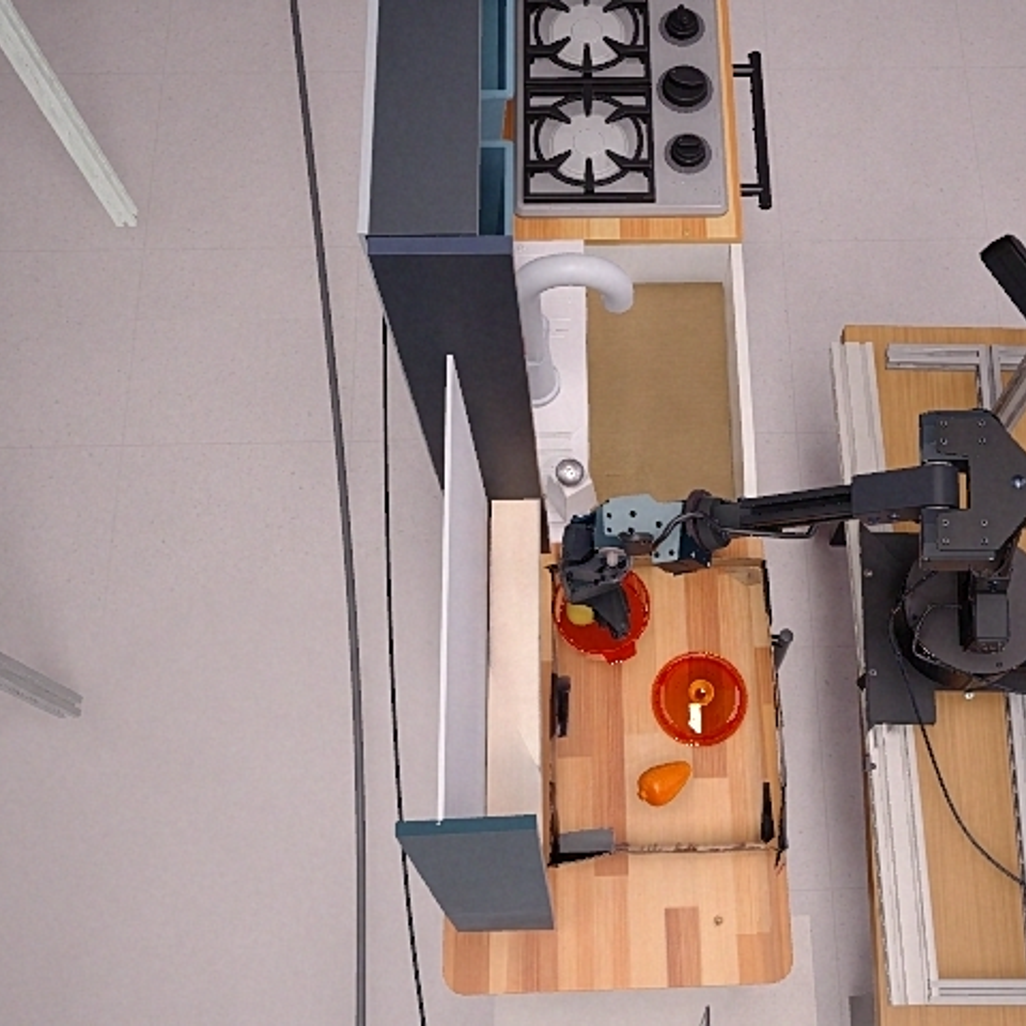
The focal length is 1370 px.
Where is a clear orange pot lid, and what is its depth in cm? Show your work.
Pixel: (702, 710)
Endpoints: (652, 698), (747, 698)
Size in the image = 747 - 652 = 95 px
True size ~ 8.4 cm
Distance = focal length * true size / size in the image = 1370 * 8.4 / 95 = 121.1 cm
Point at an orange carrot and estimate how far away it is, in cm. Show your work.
Pixel: (657, 779)
Endpoints: (642, 801), (682, 760)
Size in the image = sqrt((682 - 642)**2 + (801 - 760)**2) = 57 px
True size ~ 4.9 cm
Distance = focal length * true size / size in the image = 1370 * 4.9 / 57 = 117.8 cm
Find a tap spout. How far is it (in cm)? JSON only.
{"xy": [539, 278], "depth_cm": 111.4}
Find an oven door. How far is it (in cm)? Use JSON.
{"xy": [766, 189], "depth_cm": 146.9}
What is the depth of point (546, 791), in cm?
118.2
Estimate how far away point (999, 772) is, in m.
1.21
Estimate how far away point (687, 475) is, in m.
1.40
